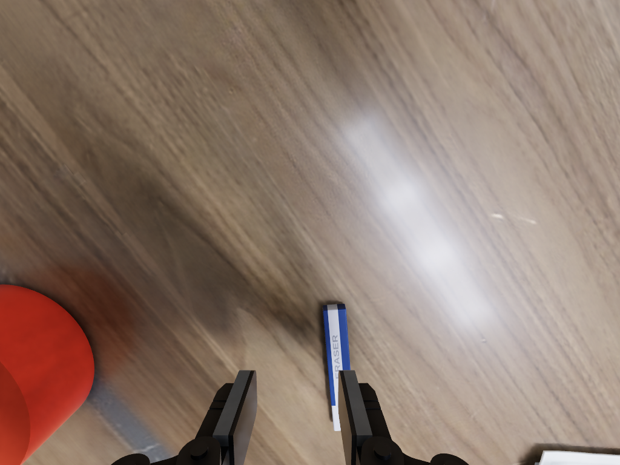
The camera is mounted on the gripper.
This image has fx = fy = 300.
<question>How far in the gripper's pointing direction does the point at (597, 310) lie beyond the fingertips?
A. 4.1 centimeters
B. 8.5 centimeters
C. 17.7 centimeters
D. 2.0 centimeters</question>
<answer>A</answer>
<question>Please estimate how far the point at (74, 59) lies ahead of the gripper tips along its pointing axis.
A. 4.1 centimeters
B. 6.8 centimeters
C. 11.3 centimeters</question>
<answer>A</answer>
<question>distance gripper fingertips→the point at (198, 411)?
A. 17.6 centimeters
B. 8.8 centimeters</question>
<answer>B</answer>
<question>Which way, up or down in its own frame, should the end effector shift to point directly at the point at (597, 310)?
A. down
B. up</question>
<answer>B</answer>
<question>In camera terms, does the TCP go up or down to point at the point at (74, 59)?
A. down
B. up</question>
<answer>B</answer>
